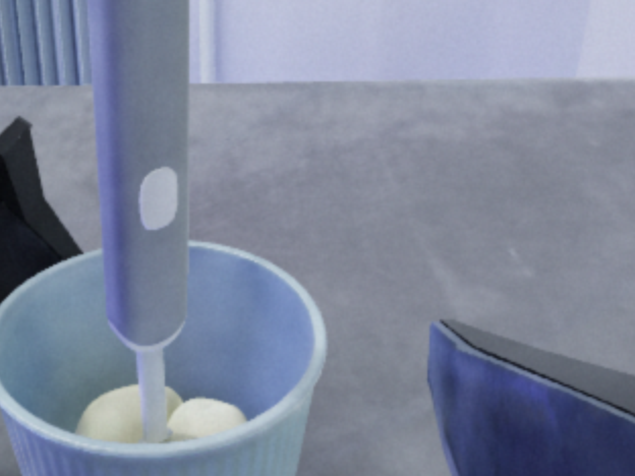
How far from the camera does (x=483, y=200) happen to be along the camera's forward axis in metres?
0.500

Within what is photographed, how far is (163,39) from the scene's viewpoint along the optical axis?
0.160 metres

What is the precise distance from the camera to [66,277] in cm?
24.1

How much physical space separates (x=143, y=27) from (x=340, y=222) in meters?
0.320

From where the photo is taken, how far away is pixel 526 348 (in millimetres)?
114

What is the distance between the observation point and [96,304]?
251mm

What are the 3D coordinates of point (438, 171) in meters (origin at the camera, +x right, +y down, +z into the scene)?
(0.067, -0.039, 0.525)

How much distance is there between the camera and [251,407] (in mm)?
265

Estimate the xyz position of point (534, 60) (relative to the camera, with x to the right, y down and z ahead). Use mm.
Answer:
(316, -267, 1376)

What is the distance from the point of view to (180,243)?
19.1cm

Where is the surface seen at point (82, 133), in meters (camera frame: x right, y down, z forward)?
(-0.149, -0.067, 0.550)

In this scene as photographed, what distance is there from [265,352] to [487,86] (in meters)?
0.428

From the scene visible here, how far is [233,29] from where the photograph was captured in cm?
129.3

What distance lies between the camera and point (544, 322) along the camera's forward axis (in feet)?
1.344
